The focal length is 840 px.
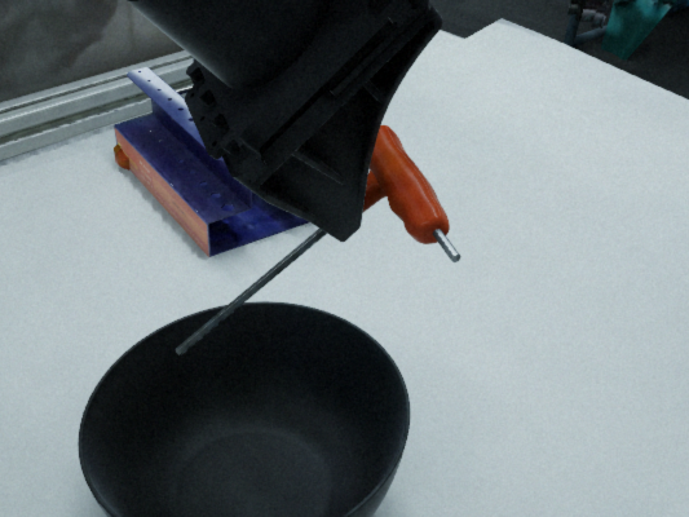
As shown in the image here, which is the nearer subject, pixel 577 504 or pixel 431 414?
pixel 577 504

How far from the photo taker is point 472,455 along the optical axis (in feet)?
1.640

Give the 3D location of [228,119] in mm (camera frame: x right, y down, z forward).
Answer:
(-44, -53, 317)

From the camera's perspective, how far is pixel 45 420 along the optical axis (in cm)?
51.1

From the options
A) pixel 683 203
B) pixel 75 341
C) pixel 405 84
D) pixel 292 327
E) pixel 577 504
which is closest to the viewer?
pixel 577 504

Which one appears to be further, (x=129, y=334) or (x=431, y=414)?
(x=129, y=334)

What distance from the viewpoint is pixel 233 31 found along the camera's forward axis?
0.957ft

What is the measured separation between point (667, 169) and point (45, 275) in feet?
1.828

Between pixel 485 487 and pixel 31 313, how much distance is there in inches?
13.30

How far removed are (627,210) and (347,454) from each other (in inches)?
14.81

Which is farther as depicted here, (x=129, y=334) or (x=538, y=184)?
(x=538, y=184)

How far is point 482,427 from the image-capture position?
0.519 metres

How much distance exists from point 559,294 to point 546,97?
34.5 centimetres

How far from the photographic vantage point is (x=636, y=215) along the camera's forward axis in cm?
72.0

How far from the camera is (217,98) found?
0.329m

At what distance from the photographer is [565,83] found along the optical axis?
0.935 meters

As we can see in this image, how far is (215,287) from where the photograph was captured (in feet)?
2.044

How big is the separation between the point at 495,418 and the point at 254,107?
0.969 ft

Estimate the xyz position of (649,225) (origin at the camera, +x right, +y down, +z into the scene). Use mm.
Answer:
(255, -28, 708)

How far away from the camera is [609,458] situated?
493mm

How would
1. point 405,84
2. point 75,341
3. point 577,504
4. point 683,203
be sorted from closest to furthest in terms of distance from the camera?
point 577,504 → point 75,341 → point 683,203 → point 405,84

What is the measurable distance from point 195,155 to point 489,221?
256 millimetres

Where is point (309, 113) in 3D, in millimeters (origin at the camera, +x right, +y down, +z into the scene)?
(-13, -56, 320)
